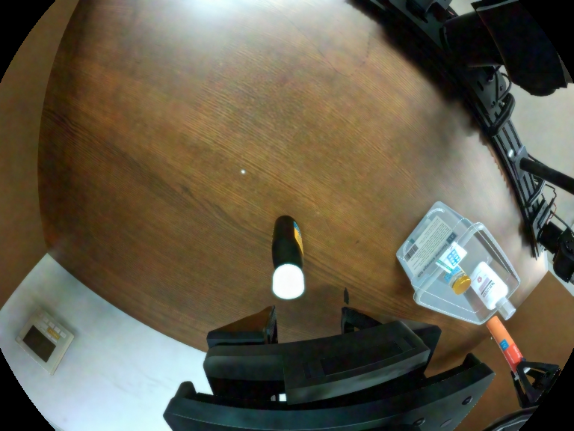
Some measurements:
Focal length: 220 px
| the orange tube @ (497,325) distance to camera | 22 cm |
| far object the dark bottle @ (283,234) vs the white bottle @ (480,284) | the white bottle |
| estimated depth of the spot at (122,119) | 22 cm |
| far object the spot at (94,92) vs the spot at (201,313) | the spot at (201,313) |
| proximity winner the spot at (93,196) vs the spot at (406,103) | the spot at (406,103) |
